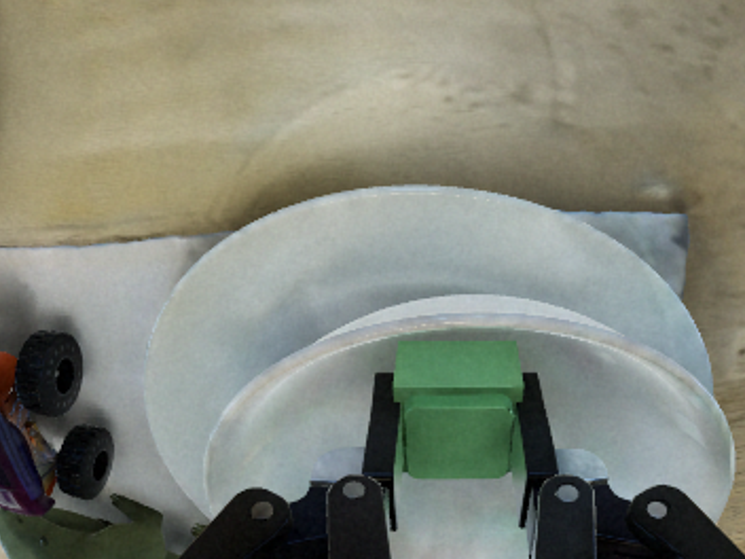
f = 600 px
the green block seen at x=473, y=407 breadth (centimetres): 3
